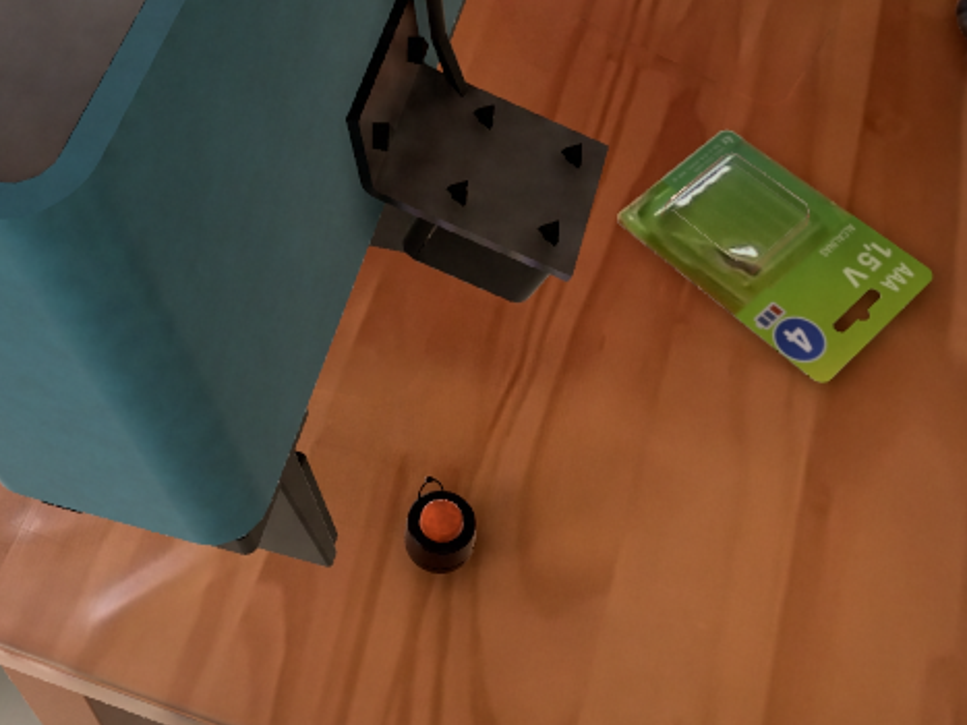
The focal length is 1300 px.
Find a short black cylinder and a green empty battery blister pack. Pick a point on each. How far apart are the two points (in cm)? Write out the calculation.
Short black cylinder: pixel (429, 520), depth ≈ 48.5 cm
Green empty battery blister pack: pixel (773, 249), depth ≈ 58.1 cm
Gap in the image plane ≈ 18.9 cm
Depth gap = 58.1 − 48.5 = 9.6 cm
Straight-line distance = √(gap in the image plane² + depth gap²) = √(18.9² + 9.6²) = 21.2 cm
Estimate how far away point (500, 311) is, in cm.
57.3
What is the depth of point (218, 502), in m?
0.18
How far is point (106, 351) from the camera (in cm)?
14.2
